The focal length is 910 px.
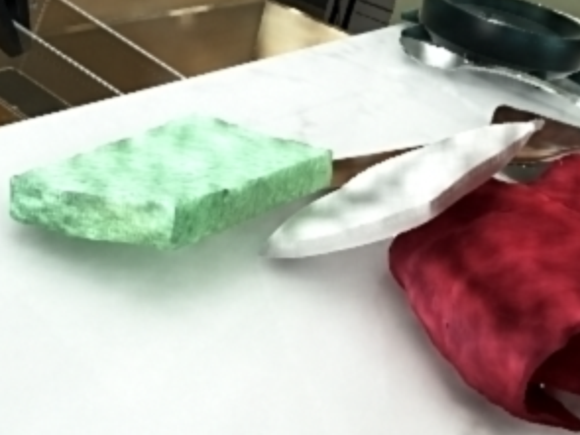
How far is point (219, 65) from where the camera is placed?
3.341 ft

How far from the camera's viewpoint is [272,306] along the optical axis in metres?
0.308

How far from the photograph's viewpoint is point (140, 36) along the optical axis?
86.9cm

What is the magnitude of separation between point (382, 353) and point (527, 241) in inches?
2.34

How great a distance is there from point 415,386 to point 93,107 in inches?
8.28

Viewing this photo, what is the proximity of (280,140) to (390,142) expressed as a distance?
121 millimetres

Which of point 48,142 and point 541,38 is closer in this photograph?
point 48,142

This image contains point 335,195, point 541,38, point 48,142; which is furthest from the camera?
point 541,38

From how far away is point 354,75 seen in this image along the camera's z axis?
55.9 centimetres

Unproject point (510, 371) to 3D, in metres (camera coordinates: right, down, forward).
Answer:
(0.062, 0.043, 0.259)

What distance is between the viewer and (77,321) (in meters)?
0.274

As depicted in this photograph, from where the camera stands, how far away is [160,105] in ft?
1.441

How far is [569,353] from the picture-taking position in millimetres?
298

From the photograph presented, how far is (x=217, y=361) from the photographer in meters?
0.274

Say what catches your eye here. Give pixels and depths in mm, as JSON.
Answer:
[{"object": "white sponge", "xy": [392, 211], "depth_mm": 294}, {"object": "green sponge", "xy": [160, 172], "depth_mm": 309}]

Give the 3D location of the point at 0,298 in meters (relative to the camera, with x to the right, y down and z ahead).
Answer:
(-0.087, 0.024, 0.274)

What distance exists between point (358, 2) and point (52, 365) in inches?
89.46
